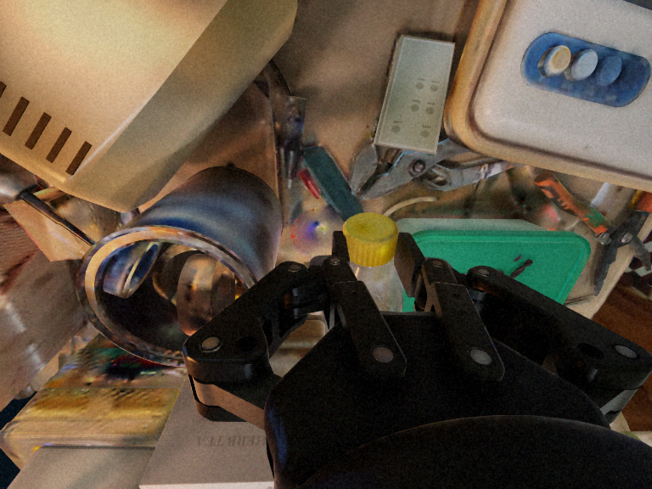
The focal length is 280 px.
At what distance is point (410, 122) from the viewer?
228 mm

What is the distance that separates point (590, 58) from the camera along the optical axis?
0.18 metres

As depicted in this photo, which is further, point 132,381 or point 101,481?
point 132,381

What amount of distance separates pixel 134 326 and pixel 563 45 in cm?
33.1

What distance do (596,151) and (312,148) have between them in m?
0.22

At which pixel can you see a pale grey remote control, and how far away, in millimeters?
(417, 121), 228 millimeters

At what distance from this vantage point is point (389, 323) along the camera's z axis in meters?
0.09

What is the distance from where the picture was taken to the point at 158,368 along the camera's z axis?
0.886ft

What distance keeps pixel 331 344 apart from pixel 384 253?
0.08 meters

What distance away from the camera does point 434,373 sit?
0.244 ft

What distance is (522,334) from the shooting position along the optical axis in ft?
0.35

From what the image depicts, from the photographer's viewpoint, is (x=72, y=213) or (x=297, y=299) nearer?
(x=297, y=299)

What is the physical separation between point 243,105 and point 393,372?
224 millimetres

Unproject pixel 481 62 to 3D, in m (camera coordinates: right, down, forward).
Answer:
(0.104, -0.121, 0.185)

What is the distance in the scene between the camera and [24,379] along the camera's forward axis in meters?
0.26

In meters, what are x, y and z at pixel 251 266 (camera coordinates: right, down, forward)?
(-0.041, 0.012, 0.154)

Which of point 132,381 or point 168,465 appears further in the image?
point 132,381

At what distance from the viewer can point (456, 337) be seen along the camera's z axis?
7.8cm
